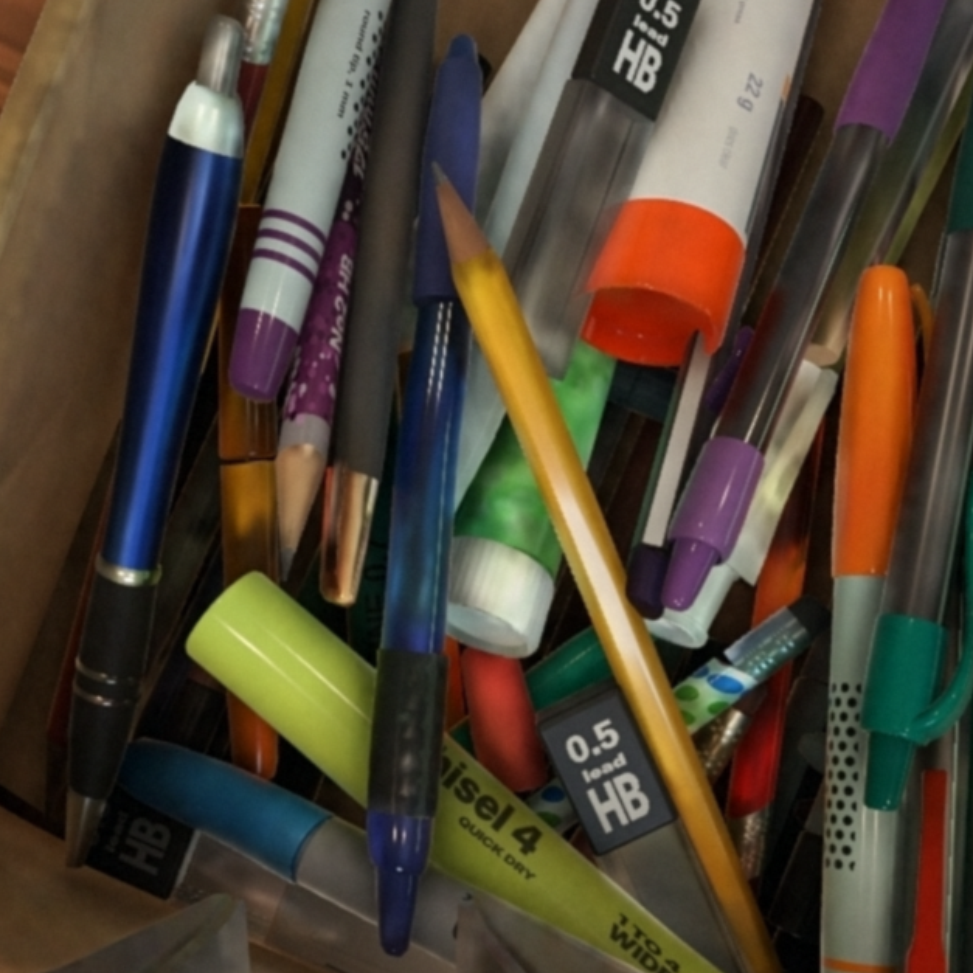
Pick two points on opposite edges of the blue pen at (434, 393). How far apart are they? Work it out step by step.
True size ≈ 14.2 cm
Edges: (389, 954), (464, 34)
Apparent size = √((464 − 389)² + (954 − 34)²) = 923 px
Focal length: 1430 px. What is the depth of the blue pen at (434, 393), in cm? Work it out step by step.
Distance = focal length × true size ÷ apparent size = 1430 × 14.2 ÷ 923 = 22.0 cm
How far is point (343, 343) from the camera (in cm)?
22.4
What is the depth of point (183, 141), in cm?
21.7
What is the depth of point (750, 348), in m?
0.229
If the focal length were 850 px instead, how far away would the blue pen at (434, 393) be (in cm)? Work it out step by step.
Distance = focal length × true size ÷ apparent size = 850 × 14.2 ÷ 923 = 13.1 cm
